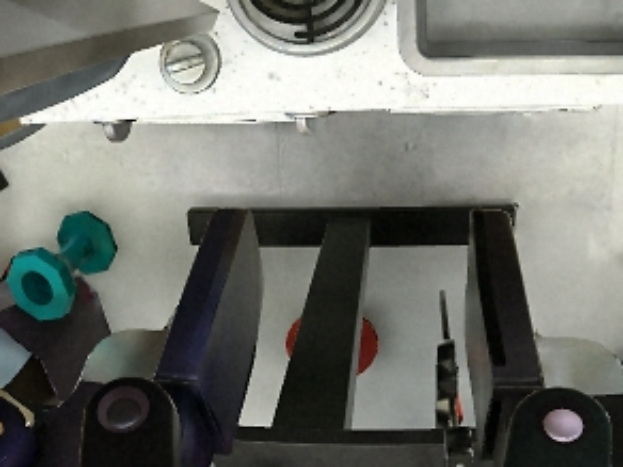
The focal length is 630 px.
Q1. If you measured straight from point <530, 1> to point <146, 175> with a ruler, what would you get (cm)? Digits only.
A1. 84.1

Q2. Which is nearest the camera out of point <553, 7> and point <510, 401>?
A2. point <510, 401>

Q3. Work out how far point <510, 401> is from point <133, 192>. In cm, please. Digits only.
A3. 117.5

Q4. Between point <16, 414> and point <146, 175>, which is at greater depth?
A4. point <146, 175>

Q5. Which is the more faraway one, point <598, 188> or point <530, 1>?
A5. point <598, 188>

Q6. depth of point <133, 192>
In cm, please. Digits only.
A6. 118.6

